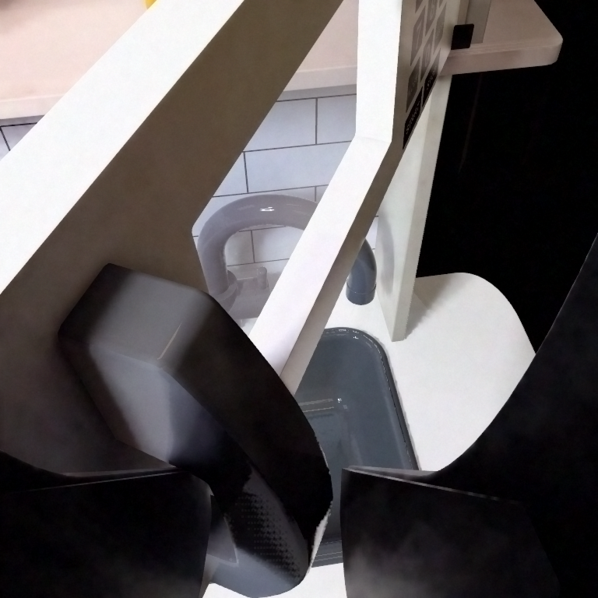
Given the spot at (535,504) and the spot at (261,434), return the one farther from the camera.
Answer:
the spot at (261,434)
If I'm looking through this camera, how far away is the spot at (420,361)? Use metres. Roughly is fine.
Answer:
0.51 meters
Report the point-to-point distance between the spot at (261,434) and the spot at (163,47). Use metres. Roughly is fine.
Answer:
0.06 meters
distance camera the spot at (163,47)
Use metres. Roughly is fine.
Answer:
0.09 meters
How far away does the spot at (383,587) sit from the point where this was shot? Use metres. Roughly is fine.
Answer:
0.07 meters
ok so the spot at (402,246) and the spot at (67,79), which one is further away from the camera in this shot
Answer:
the spot at (402,246)
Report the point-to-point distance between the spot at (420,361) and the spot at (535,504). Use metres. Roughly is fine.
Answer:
0.49 meters
